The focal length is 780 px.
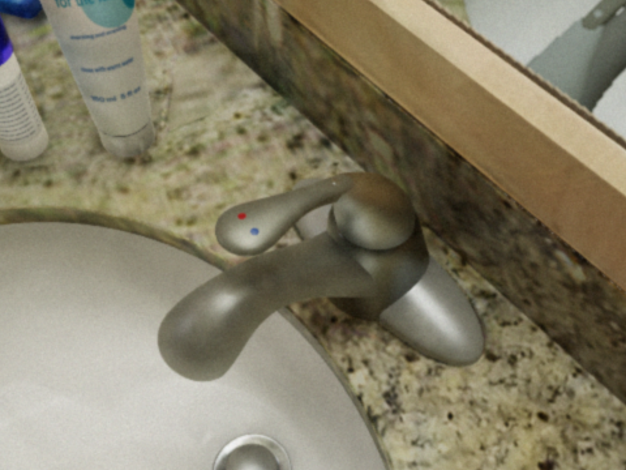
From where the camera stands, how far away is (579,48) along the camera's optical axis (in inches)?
13.40

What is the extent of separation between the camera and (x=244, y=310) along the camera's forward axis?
376mm

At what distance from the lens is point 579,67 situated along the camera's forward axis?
1.134ft

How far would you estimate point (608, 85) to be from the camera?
1.109 ft

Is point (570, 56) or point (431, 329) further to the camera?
point (431, 329)

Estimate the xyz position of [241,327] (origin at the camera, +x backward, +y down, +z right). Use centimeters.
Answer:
(-37.7, 4.4, -3.4)

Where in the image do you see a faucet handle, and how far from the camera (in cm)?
(381, 210), 39.2 cm

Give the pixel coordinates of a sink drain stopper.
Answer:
(261,465)

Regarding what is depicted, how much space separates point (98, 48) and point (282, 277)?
18.5 centimetres

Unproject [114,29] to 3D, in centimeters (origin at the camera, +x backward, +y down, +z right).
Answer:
(-45.9, -11.8, -11.4)

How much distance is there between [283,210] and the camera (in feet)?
1.16

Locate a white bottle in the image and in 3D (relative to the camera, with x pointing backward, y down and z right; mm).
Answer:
[30, 136], at (-518, -64, -182)

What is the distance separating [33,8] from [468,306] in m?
0.40

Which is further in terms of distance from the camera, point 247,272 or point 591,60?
point 247,272

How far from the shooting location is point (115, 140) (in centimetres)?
52.1

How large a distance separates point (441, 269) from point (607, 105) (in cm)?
15.5

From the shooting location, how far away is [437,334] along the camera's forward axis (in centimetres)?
44.1

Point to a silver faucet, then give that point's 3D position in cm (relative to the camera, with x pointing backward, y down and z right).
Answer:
(298, 272), at (-39.4, 1.9, -0.7)

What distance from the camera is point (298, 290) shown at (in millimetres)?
394

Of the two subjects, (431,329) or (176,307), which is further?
(431,329)

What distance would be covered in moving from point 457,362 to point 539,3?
20.1 centimetres
